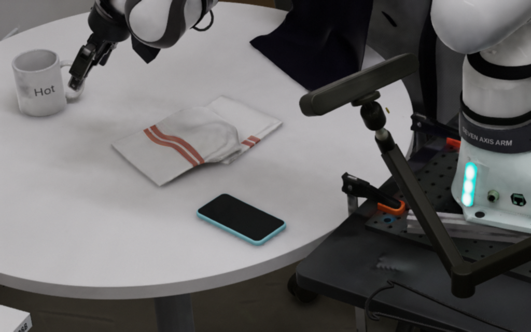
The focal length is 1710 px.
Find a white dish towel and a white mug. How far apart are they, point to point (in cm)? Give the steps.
White dish towel: at (222, 120), depth ≈ 292.3 cm
White mug: at (46, 84), depth ≈ 300.3 cm
Gap in the image plane ≈ 31.7 cm
Depth gap = 300.3 − 292.3 = 8.0 cm
Total distance = √(gap in the image plane² + depth gap²) = √(31.7² + 8.0²) = 32.7 cm
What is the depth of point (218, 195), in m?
2.797
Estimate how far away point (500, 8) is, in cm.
228.2
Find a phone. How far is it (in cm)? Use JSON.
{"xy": [217, 212], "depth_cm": 273.9}
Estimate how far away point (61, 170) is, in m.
2.888
